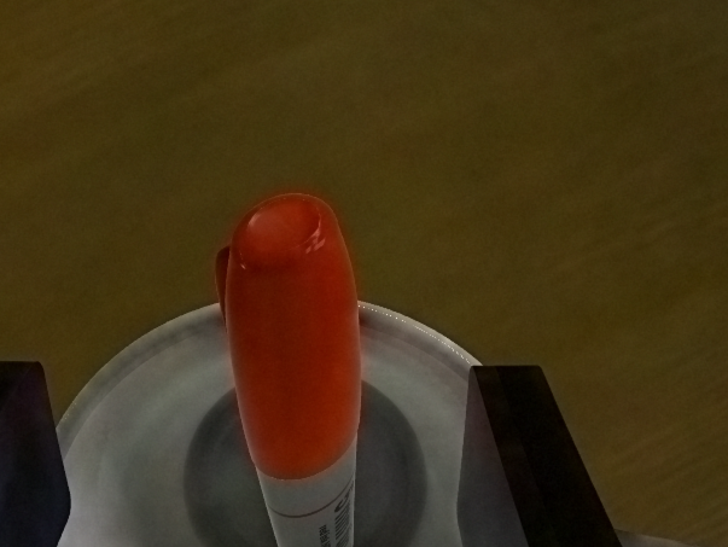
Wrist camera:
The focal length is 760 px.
distance from camera to pixel (420, 57) (cm) = 21.9
the marker located at (324, 543) depth (cm) = 15.2
pixel (391, 251) distance from viewpoint (cm) = 21.5
